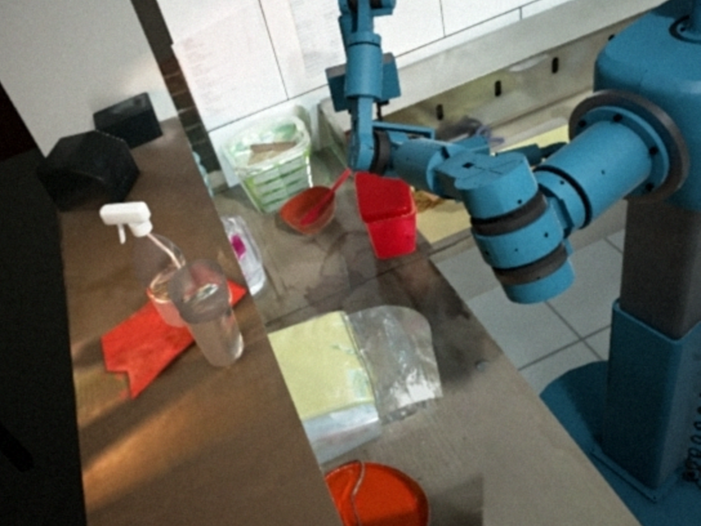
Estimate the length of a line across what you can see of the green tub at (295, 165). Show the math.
Actual size: about 20.5 cm
Endpoints: (240, 182), (310, 138)
Apparent size = sqrt((310 - 240)^2 + (182 - 138)^2) = 83 px
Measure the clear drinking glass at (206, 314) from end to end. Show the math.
Actual size: about 17.0 cm
Endpoints: (189, 263), (223, 366)
Apparent size = sqrt((223 - 189)^2 + (366 - 263)^2) = 108 px
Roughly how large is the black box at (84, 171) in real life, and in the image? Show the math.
Actual size: about 20.0 cm
Endpoints: (42, 183), (133, 159)
Apparent size = sqrt((133 - 42)^2 + (183 - 159)^2) = 94 px
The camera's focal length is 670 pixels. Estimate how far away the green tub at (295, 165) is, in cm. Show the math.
Depth = focal length * actual size / apparent size = 670 * 20.5 / 83 = 165.5 cm
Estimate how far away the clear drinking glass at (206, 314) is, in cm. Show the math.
Depth = focal length * actual size / apparent size = 670 * 17.0 / 108 = 105.5 cm
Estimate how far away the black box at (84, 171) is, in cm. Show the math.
Depth = focal length * actual size / apparent size = 670 * 20.0 / 94 = 142.6 cm
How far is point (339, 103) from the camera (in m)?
1.373
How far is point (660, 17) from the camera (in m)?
0.979
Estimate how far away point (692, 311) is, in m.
1.199
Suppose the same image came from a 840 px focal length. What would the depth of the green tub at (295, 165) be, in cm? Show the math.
Depth = focal length * actual size / apparent size = 840 * 20.5 / 83 = 207.5 cm
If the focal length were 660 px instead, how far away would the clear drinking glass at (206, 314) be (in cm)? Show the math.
Depth = focal length * actual size / apparent size = 660 * 17.0 / 108 = 103.9 cm
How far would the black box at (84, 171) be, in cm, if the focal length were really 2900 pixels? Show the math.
Depth = focal length * actual size / apparent size = 2900 * 20.0 / 94 = 617.0 cm
